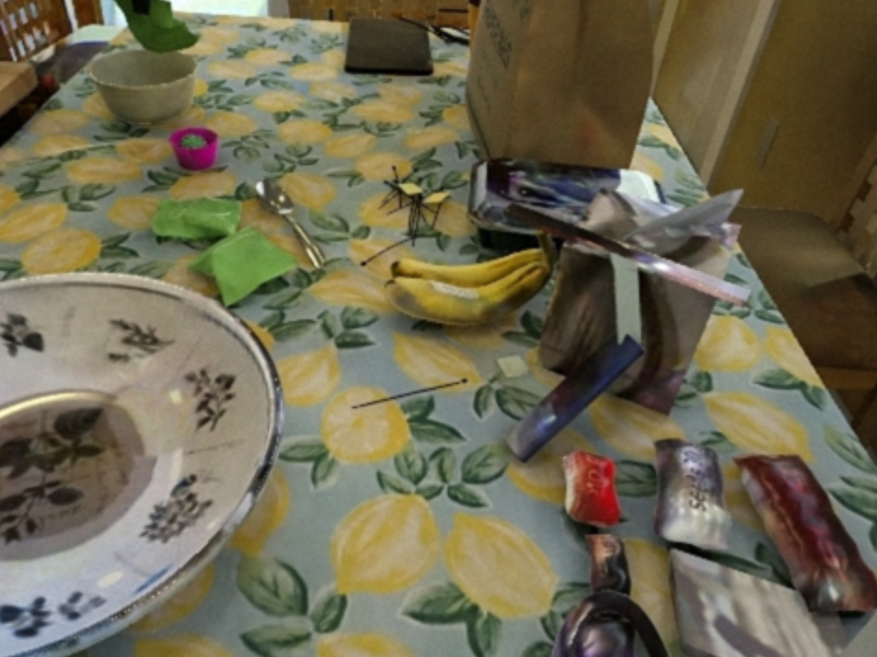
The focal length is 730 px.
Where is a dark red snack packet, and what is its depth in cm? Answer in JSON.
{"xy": [799, 498], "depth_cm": 51.2}
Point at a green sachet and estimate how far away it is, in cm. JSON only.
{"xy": [162, 25], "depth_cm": 89.8}
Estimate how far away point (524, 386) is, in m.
0.630
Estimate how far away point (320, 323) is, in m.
0.667
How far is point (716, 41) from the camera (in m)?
2.307
